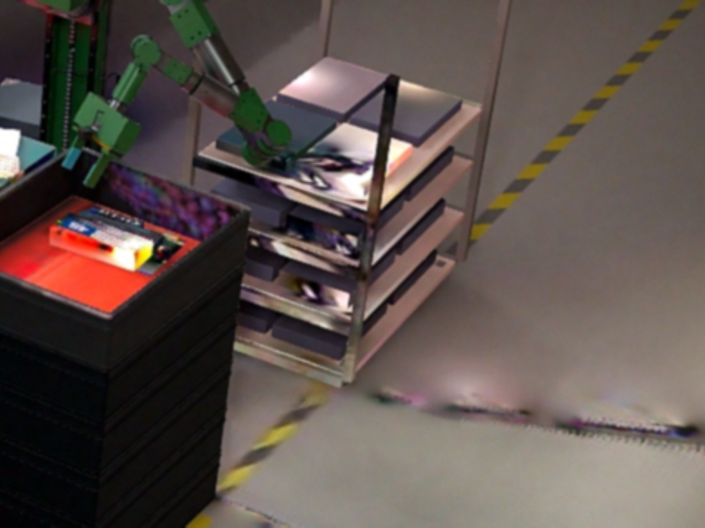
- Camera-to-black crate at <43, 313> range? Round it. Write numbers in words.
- fourteen feet
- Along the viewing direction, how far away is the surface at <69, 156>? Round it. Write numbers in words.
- fifteen feet
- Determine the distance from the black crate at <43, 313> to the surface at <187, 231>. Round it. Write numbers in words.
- two feet
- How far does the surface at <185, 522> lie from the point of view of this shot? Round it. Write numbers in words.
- sixteen feet
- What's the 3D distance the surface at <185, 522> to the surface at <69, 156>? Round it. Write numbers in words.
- three feet
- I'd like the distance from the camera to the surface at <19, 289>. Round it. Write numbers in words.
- fourteen feet
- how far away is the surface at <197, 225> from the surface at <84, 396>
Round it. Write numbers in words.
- two feet
